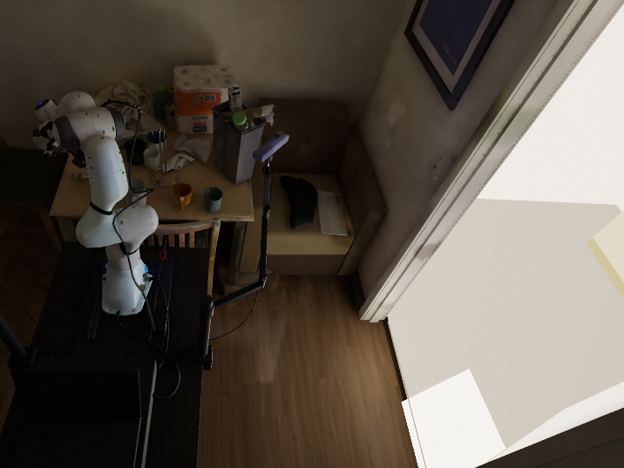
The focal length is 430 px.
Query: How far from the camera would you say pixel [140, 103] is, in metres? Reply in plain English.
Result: I'd estimate 2.24 m.
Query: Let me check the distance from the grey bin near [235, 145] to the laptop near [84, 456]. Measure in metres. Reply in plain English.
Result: About 1.27 m.
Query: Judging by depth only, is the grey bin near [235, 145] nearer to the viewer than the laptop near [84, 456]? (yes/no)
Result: No.
